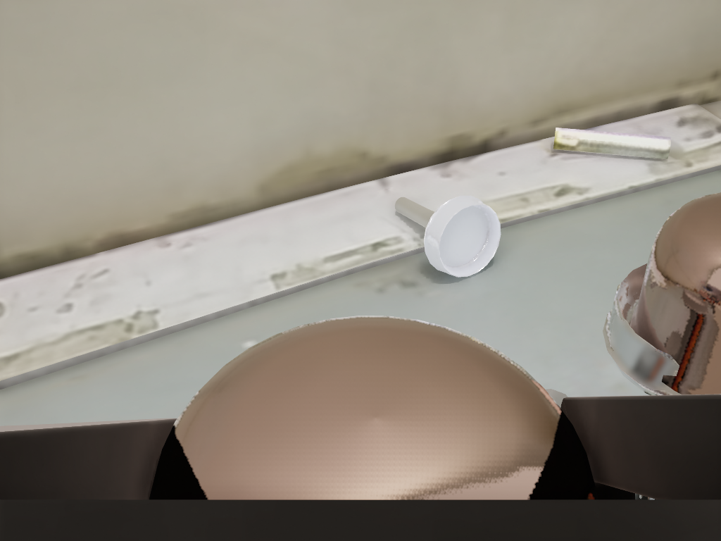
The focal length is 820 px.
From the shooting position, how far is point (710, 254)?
0.683ft

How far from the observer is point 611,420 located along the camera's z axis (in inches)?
3.54

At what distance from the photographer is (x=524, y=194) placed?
2.048ft

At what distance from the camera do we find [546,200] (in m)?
0.617

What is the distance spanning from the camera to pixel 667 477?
2.99 inches

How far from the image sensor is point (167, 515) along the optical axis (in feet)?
0.110

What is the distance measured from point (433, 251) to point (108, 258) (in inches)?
8.98

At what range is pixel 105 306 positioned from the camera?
1.757 feet

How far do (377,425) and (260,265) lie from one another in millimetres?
481

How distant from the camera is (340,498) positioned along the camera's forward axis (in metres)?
0.082

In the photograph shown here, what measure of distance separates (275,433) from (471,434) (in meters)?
0.021

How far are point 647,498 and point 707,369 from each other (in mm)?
87

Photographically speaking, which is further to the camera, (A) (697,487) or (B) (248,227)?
(B) (248,227)

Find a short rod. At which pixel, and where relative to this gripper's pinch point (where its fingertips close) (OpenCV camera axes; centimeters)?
(656, 147), offset (23.2, -12.3, 53.6)

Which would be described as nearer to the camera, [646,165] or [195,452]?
[195,452]

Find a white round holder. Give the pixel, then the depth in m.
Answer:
(452, 250), 0.550 m

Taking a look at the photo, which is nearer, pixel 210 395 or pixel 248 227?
pixel 210 395

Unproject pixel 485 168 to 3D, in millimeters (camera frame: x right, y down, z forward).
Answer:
(100, -82, 658)

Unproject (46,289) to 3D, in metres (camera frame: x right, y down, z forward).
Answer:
(-0.210, 0.013, 0.551)
